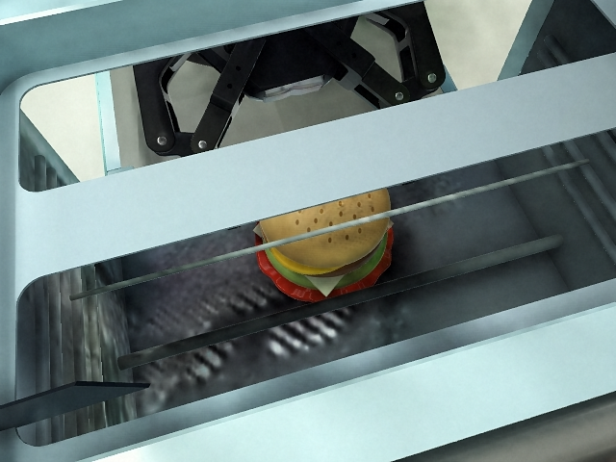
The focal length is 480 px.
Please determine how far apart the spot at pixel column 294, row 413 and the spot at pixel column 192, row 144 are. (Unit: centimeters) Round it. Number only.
17

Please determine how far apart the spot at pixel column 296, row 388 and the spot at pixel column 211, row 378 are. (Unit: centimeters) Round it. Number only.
16

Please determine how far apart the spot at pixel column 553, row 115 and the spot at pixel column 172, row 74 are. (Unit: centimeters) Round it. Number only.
18

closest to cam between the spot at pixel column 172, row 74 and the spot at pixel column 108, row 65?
spot at pixel column 108, row 65

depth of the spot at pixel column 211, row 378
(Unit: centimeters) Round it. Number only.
25

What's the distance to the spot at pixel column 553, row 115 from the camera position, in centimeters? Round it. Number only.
14

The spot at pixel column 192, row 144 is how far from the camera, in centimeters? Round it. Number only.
23

